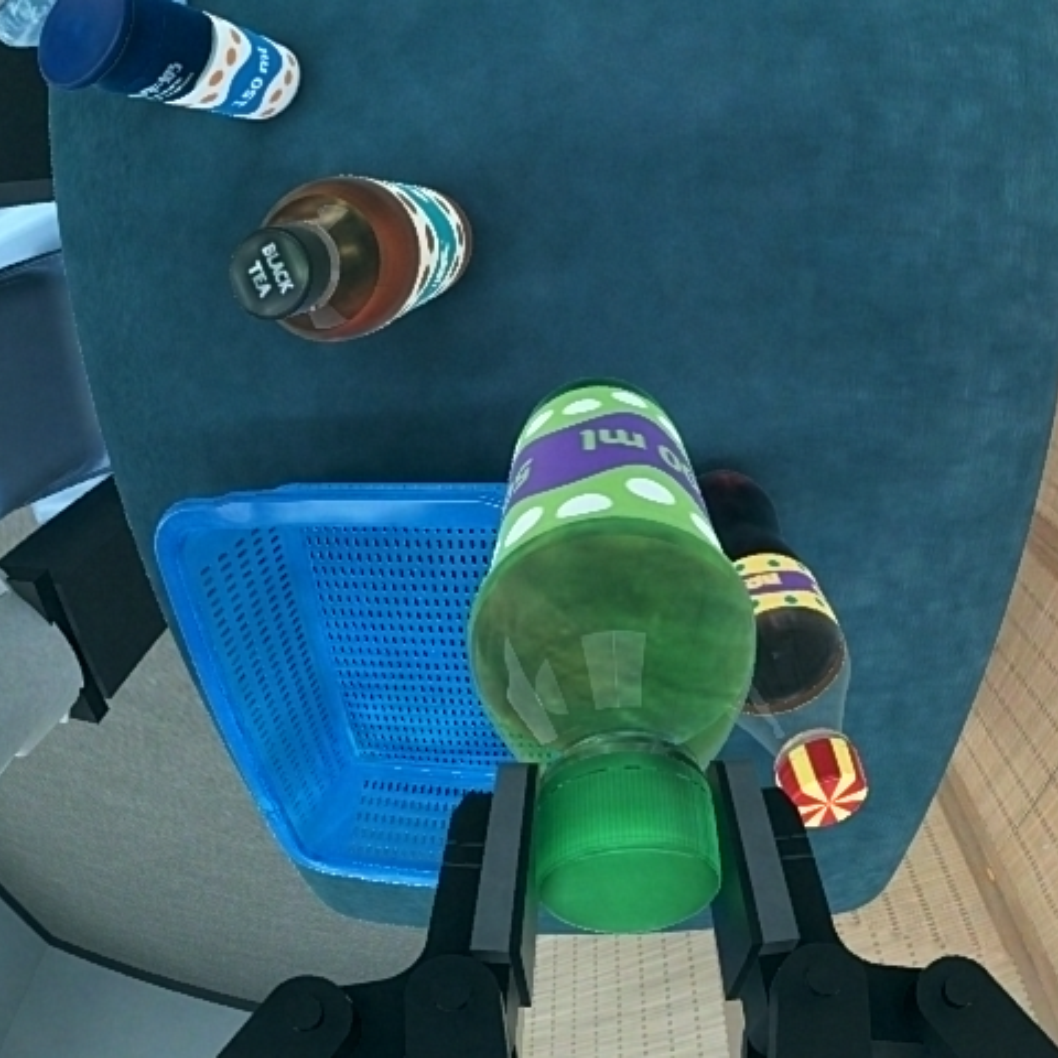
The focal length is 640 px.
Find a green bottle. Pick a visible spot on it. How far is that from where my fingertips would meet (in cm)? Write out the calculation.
Where the fingertips would meet: pixel (625, 822), depth ≈ 10.2 cm
Green bottle: pixel (596, 649), depth ≈ 11.2 cm
Ahead = object depth − fingertip depth = 11.2 − 10.2 = 1.0 cm
Right of the fingertips ≈ -0.5 cm
Down from the fingertips ≈ -2.9 cm
Total distance = √(ahead² + right² + down²) = √(1.0² + (-0.5)² + (-2.9)²) = 3.1 cm
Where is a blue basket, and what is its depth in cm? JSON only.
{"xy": [188, 536], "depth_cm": 31.7}
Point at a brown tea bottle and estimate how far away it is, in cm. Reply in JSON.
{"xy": [384, 274], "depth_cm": 20.3}
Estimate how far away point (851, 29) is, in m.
0.27
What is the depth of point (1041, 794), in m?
0.85
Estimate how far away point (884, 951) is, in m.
0.86
